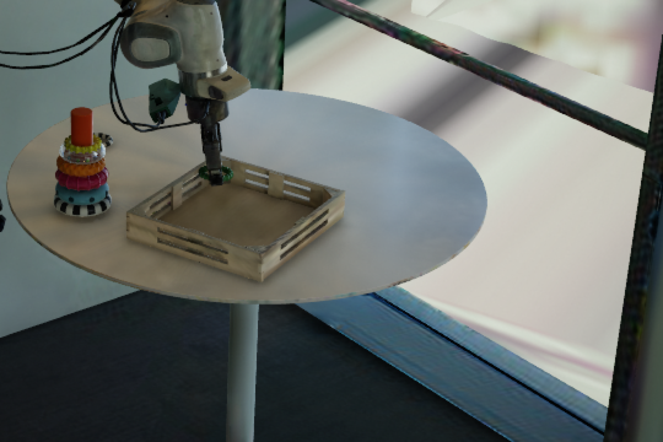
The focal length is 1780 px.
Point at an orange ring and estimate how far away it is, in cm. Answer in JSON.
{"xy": [74, 168], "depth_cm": 320.4}
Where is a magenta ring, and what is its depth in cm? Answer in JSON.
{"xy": [98, 181], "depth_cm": 322.6}
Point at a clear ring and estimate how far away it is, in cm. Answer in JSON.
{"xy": [82, 160], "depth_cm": 319.7}
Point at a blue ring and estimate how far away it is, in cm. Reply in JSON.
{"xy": [80, 195], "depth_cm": 322.2}
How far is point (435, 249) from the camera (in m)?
3.195
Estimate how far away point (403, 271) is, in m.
3.116
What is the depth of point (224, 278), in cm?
306.9
